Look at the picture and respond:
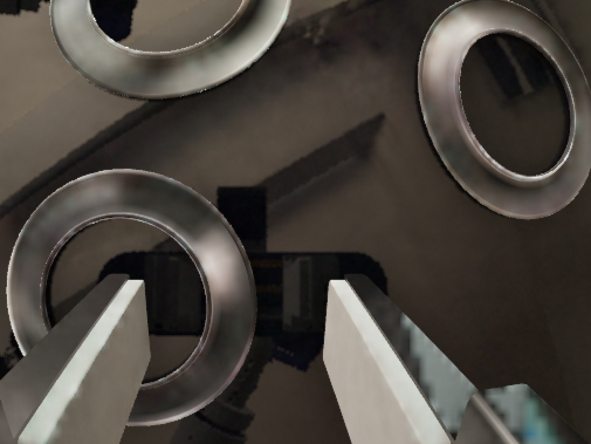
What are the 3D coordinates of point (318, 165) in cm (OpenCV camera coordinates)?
(0.6, -1.4, 10.3)

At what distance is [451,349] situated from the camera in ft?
0.355

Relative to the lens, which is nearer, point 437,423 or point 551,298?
point 437,423

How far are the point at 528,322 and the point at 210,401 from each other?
0.305 ft

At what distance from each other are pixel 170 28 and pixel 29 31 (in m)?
0.041

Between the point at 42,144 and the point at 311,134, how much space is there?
0.226 ft

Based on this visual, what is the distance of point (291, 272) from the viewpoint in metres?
0.102

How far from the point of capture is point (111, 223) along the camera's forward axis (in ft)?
0.318

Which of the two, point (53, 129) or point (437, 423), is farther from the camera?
point (53, 129)

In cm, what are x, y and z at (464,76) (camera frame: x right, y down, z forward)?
(4.8, -4.0, 10.8)

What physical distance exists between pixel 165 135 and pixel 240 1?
4.1cm

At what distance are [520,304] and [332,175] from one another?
2.62 inches

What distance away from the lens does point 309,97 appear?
0.337ft

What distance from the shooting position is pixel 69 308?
0.096m

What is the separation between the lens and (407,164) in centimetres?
10.6

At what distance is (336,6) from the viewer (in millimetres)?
104

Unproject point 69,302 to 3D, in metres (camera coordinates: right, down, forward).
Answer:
(-0.057, 0.020, 0.096)

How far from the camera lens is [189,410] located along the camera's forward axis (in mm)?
98

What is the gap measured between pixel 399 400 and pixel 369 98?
8.0cm

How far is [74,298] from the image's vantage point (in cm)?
9.6
